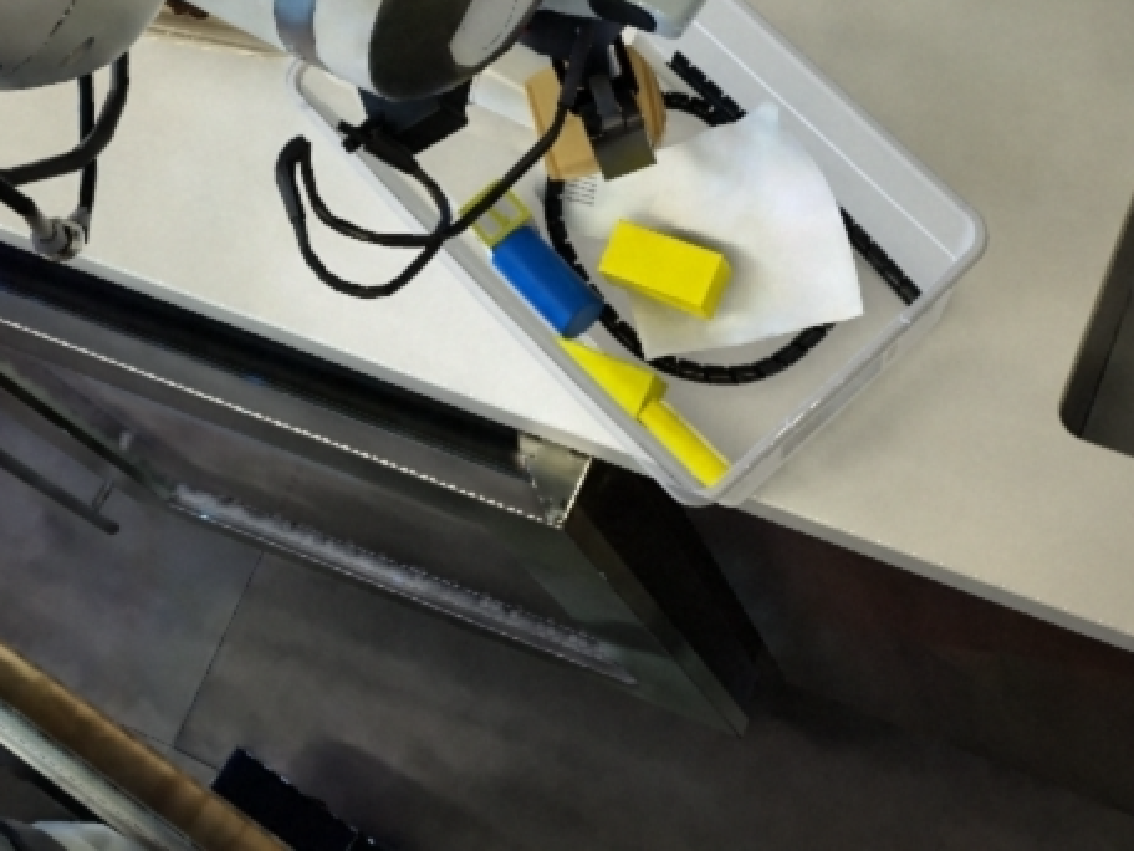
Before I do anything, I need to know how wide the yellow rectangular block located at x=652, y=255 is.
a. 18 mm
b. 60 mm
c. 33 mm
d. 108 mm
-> c
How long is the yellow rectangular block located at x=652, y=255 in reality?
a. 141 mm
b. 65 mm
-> b
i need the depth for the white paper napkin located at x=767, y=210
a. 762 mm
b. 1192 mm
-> b
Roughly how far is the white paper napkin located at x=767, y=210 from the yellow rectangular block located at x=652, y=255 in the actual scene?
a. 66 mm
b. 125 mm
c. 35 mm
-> a
